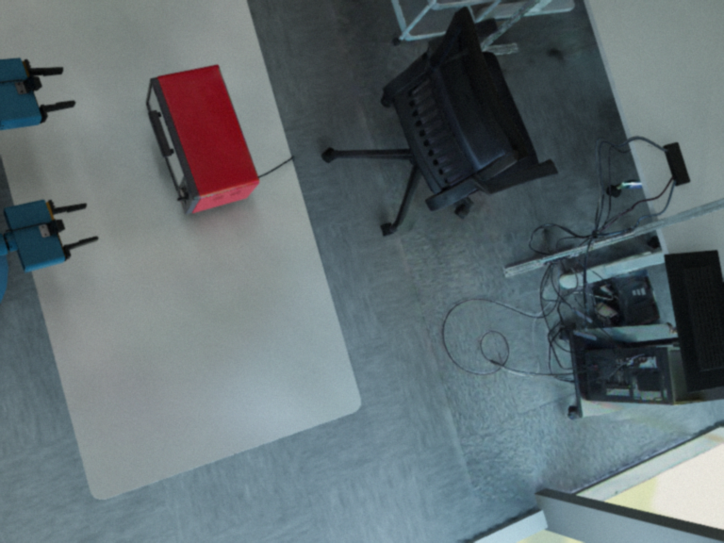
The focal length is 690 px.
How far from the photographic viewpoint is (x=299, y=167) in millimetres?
2852

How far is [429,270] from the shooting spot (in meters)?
2.999

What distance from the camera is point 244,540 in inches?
100.65

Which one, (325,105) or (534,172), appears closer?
(534,172)

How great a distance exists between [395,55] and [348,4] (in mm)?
300

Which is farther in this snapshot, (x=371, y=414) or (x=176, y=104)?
(x=371, y=414)

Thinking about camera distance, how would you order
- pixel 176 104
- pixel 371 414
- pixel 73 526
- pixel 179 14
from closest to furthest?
pixel 176 104 → pixel 179 14 → pixel 73 526 → pixel 371 414

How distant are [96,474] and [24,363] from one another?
2.688 feet

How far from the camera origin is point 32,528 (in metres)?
2.317

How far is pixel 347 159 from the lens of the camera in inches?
115.59

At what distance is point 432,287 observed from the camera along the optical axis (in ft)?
9.814

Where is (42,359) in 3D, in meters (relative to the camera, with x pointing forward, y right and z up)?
(2.403, -1.107, -0.306)

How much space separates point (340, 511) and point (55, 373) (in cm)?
118.0

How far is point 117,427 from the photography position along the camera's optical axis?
1788 millimetres

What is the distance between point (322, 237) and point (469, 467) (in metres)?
1.152

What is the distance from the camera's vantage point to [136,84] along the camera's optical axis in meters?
1.936

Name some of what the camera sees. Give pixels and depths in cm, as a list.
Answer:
- toaster oven (209, 169): 177.0 cm

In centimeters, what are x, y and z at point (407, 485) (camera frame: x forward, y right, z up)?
(281.7, 18.6, -87.2)
